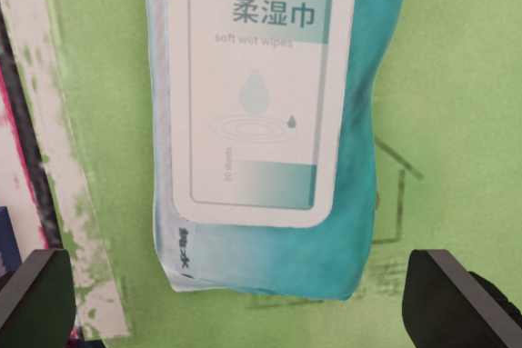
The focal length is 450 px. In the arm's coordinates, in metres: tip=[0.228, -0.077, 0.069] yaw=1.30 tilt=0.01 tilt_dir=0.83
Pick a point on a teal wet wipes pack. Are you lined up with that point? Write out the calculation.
Teal wet wipes pack: pixel (296, 221)
Spot straight below the gripper: (231, 175)
Gap right in the image ≈ 0.026 m
Gap up in the image ≈ -0.021 m
Image right, in the arm's axes = (cos(yaw), sin(yaw)) = (cos(1.30), sin(1.30)) = (0.267, 0.964)
Image up, in the arm's axes = (-sin(yaw), cos(yaw)) = (-0.964, 0.267)
Move = gap right × image right + gap up × image up = 0.026 × (0.267, 0.964) + (-0.021) × (-0.964, 0.267) = (0.027, 0.019) m
Target = tip + move = (0.228, -0.077) + (0.027, 0.019) = (0.255, -0.058) m
Length of the move = √(0.027² + 0.019²) = 0.033 m
Lined up (within 0.02 m)? 0.033 ≥ 0.02, so no
